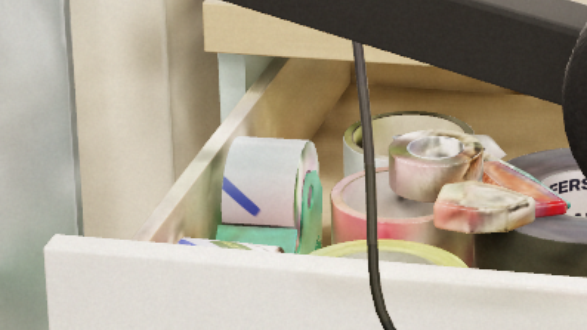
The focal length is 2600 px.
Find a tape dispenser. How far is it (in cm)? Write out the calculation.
Position in the image: (499, 185)
Opposite edges: (389, 182), (540, 182)
Size in pixels = 540 − 389 = 151 px
Actual size ≈ 9.8 cm
Depth = focal length × actual size / size in pixels = 2600 × 9.8 / 151 = 168.7 cm
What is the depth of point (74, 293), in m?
1.490
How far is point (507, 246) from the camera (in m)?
1.641
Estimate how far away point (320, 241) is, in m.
1.715
